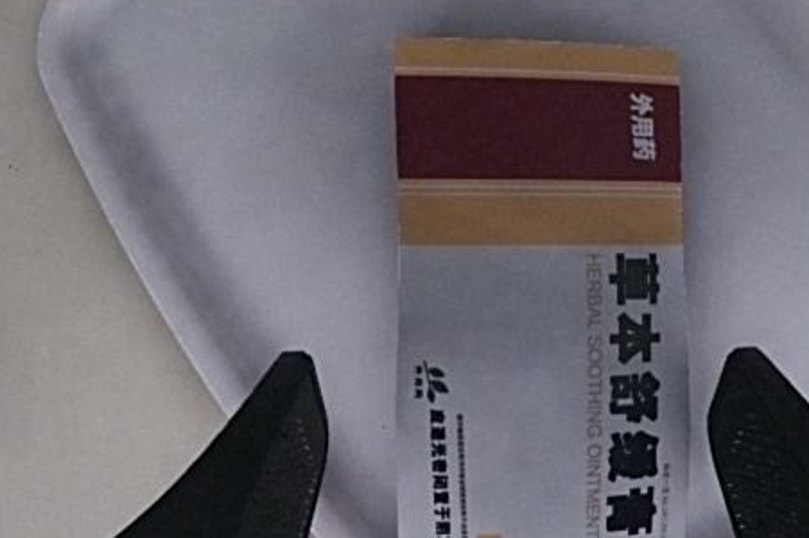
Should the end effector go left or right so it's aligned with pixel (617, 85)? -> right
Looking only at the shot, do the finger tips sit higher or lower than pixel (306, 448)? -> higher
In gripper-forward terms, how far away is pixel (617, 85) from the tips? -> 1.6 inches
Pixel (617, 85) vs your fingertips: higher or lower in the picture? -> higher
